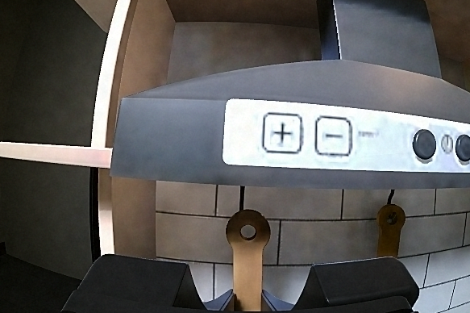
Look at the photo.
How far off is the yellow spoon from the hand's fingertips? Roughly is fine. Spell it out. Eleven centimetres
